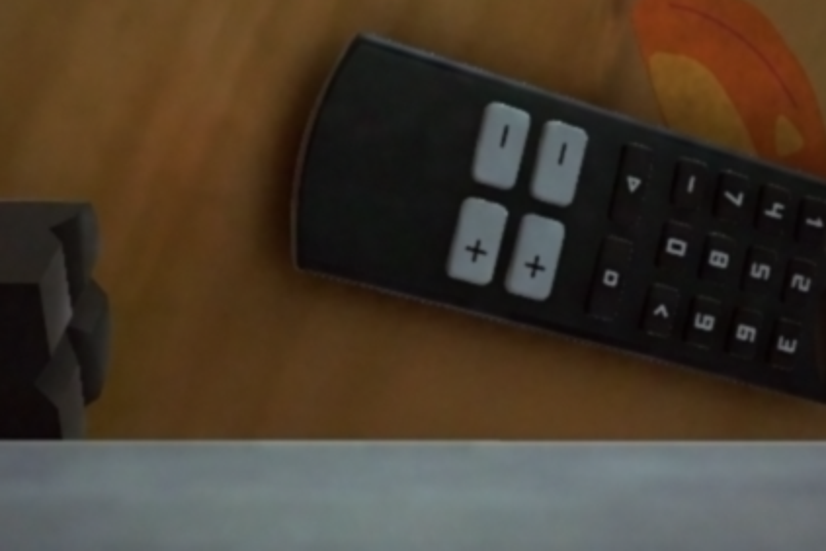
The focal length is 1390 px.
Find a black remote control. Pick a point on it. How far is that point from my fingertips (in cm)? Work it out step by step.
Where the fingertips would meet: pixel (463, 265), depth: about 12.3 cm
Black remote control: pixel (616, 260), depth: about 21.8 cm
Ahead = object depth - fingertip depth = 21.8 - 12.3 = 9.5 cm
Right of the fingertips: about 2.5 cm
Down from the fingertips: about 0.4 cm
Total distance = sqrt(ahead^2 + right^2 + down^2) = sqrt(9.5^2 + 2.5^2 + 0.4^2) = 9.8 cm
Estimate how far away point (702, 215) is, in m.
0.225
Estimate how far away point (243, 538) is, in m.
0.062
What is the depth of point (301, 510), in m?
0.063
